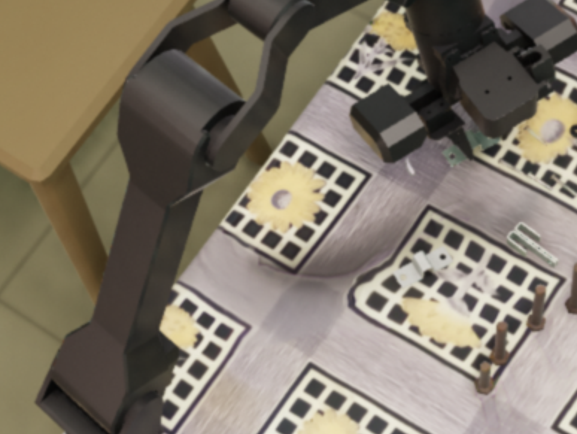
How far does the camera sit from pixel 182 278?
129.1 centimetres

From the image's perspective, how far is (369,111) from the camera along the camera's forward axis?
47.35 inches

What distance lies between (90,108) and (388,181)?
40.1cm

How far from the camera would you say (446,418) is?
1216 mm

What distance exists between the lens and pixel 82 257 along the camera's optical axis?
1.721 meters

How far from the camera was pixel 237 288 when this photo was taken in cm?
128.1

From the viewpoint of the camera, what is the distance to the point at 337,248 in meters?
1.289

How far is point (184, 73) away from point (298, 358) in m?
0.370

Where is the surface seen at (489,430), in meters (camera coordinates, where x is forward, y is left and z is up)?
(1.208, -0.159, -0.169)

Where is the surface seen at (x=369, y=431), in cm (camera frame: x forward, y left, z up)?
(121.7, -6.4, -17.2)

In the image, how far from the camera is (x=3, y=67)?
160.3 cm

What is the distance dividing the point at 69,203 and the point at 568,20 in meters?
0.646

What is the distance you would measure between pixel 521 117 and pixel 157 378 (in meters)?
0.337

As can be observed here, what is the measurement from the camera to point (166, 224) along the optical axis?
100.1cm

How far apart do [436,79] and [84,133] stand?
0.500m

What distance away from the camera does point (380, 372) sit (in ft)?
4.063

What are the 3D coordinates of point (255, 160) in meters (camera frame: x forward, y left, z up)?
(1.985, 0.043, 0.074)

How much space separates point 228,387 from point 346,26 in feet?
3.062
